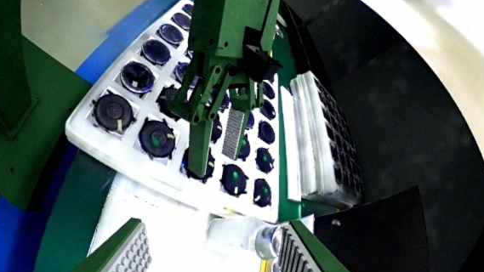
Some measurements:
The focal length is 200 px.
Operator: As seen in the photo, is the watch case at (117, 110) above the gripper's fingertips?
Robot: yes
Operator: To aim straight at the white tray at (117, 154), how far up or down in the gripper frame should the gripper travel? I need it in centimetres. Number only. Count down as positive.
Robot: -1.3
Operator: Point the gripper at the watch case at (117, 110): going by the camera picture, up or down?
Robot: up
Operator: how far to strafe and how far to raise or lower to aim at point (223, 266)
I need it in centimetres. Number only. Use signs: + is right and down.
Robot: [0.5, 18.8]
